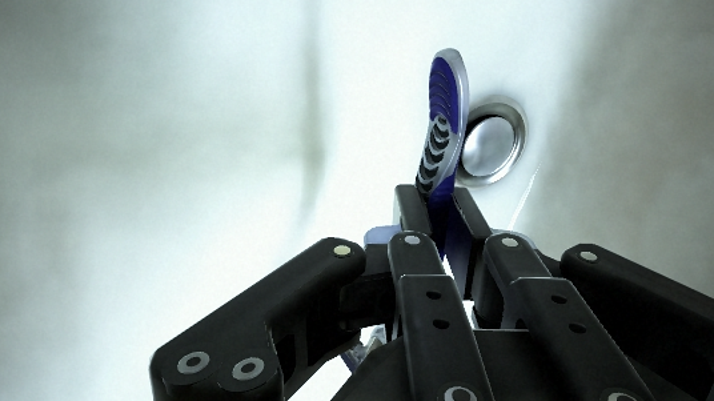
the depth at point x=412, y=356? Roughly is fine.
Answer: It's 9 centimetres away.
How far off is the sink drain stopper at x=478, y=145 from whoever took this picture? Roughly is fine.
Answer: Approximately 29 centimetres.
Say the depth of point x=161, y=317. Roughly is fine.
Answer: Approximately 22 centimetres.
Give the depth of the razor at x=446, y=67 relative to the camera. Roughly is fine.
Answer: That's 14 centimetres.
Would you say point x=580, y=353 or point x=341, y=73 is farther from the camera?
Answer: Point x=341, y=73.
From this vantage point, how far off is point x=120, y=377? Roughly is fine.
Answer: Approximately 21 centimetres.
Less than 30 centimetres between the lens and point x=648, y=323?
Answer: yes
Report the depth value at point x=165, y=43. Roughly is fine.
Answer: It's about 17 centimetres away.
